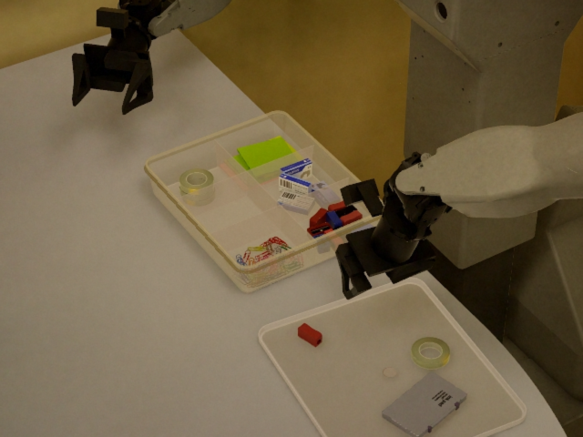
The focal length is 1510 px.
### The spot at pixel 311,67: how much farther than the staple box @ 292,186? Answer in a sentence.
Relative to the camera, the spot at pixel 311,67 is deeper than the staple box @ 292,186 by 0.67m.

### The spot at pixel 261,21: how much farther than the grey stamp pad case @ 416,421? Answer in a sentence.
Relative to the camera, the spot at pixel 261,21 is deeper than the grey stamp pad case @ 416,421 by 0.89m.

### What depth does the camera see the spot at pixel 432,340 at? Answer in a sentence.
Looking through the camera, the spot at pixel 432,340 is about 2.03m away.

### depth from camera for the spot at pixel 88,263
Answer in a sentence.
In camera coordinates, the spot at pixel 88,263 has a depth of 2.17m.

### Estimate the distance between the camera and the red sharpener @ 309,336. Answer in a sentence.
From where the picture was taken, the red sharpener @ 309,336 is about 2.03m away.

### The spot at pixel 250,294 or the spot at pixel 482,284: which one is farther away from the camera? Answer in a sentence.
Of the spot at pixel 250,294 and the spot at pixel 482,284, the more remote from the camera is the spot at pixel 482,284.

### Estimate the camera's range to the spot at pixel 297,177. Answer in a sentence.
The spot at pixel 297,177 is at a depth of 2.27m.

